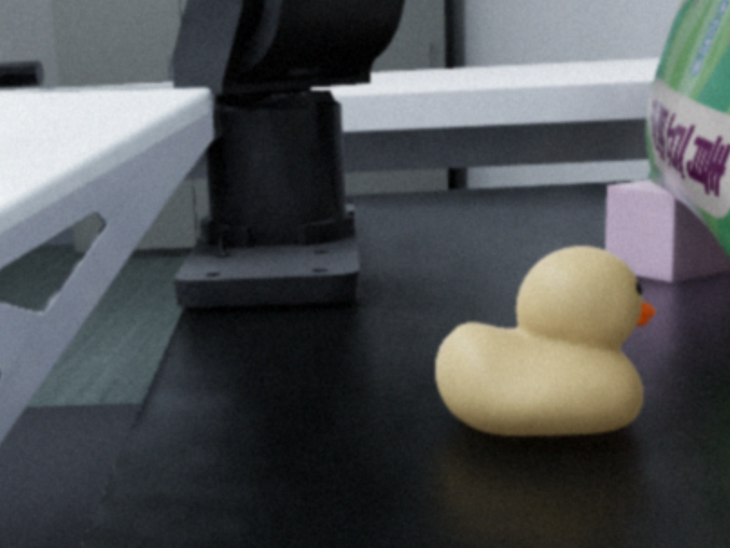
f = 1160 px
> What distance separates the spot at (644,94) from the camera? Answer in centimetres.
81.6
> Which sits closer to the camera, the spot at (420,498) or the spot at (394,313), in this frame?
spot at (420,498)
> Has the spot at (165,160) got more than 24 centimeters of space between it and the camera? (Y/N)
Y
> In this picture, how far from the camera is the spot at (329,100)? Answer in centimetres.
50.7
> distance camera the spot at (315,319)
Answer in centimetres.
41.1
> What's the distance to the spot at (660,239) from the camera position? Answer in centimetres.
44.9
